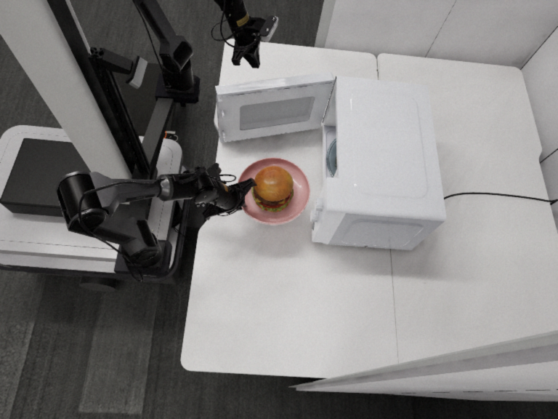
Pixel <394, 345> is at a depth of 114 centimeters.
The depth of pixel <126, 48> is 247 centimeters.
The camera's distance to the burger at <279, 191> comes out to 107 centimeters.
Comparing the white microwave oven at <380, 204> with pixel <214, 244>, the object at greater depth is pixel <214, 244>.
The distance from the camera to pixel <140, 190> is 80 centimeters.
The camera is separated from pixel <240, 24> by 104 centimeters.
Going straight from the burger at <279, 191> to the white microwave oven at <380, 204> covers 26 centimeters.
